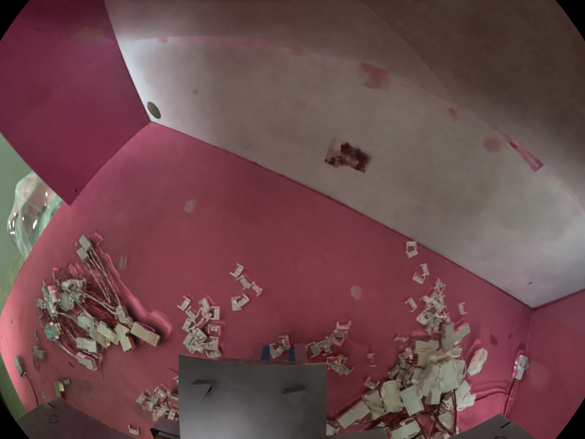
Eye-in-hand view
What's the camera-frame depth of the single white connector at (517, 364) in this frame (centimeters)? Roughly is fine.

Estimated at 14 centimeters.

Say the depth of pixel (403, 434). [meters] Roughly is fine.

It's about 0.12 meters away.

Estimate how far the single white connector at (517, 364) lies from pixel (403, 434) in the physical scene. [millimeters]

Straight line: 157 millimeters.

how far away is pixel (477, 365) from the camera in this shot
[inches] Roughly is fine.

About 5 inches from the camera.

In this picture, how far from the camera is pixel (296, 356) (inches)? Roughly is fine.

Looks like 4 inches.

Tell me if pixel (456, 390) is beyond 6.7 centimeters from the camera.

Yes.

